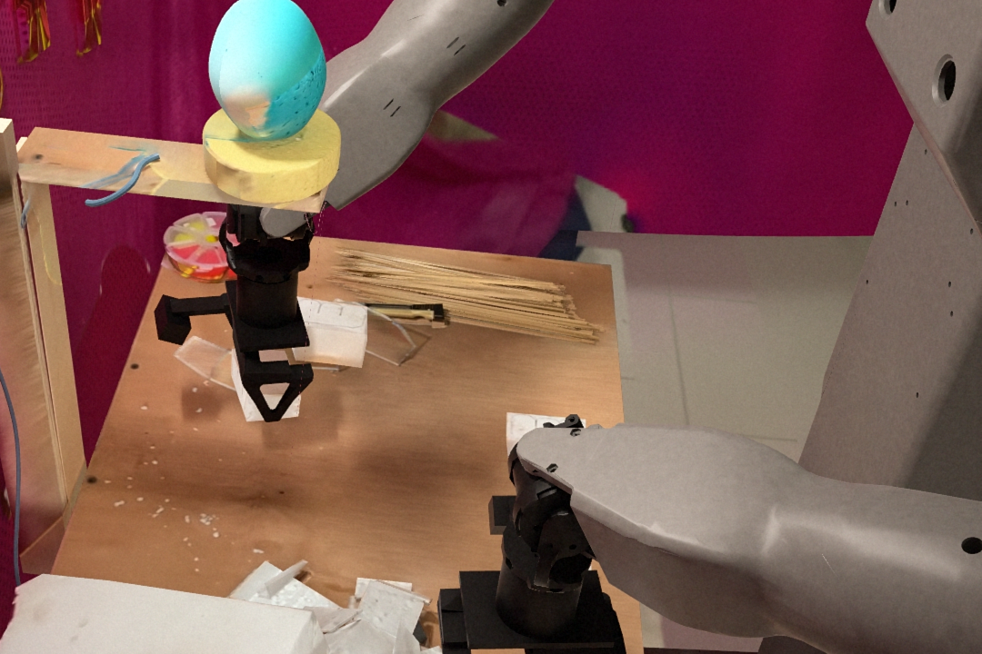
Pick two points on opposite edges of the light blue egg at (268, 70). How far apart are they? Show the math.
Real size ≈ 8.3 cm
Edges: (209, 70), (326, 70)
Apparent size = 326 - 209 = 117 px
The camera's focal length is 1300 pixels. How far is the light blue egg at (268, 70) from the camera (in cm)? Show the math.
Depth = focal length * real size / apparent size = 1300 * 8.3 / 117 = 92.2 cm
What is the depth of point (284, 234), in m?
1.130
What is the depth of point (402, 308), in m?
1.427
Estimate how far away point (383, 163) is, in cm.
112.8
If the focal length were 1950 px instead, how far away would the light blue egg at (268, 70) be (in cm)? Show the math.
Depth = focal length * real size / apparent size = 1950 * 8.3 / 117 = 138.3 cm
